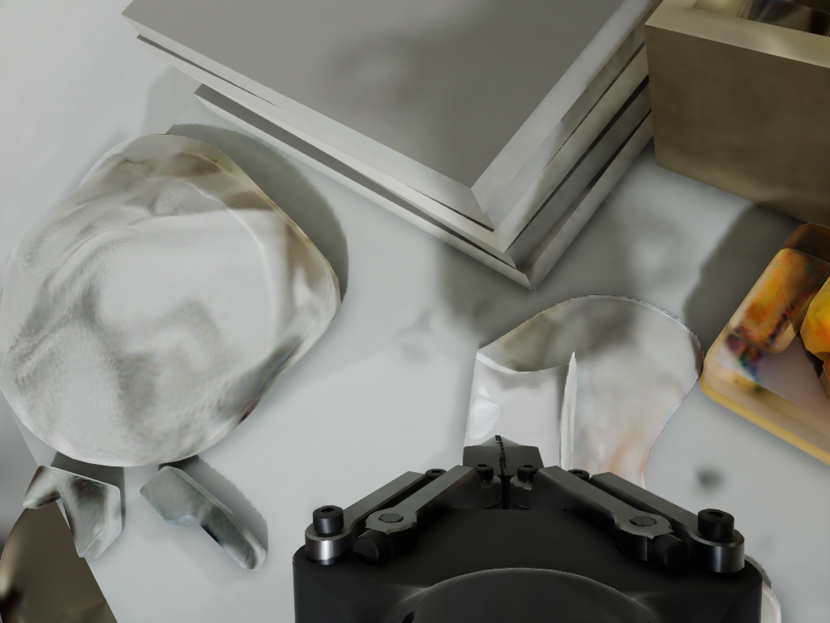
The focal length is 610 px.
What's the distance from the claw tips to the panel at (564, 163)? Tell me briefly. 0.128 m in a straight line.
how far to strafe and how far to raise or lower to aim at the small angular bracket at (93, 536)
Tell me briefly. I'd say 0.213 m to the left and 0.080 m down.
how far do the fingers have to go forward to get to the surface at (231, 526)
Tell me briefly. That'd be 0.041 m.
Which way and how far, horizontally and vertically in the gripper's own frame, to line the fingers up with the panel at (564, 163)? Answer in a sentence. The gripper should go 0.030 m to the right and 0.113 m up.
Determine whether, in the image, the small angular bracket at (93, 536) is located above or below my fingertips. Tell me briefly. In the image, the small angular bracket at (93, 536) is below the fingertips.
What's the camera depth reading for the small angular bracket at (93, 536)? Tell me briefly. Depth: 0.327 m.
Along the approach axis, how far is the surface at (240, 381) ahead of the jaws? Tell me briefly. Estimated 0.068 m.
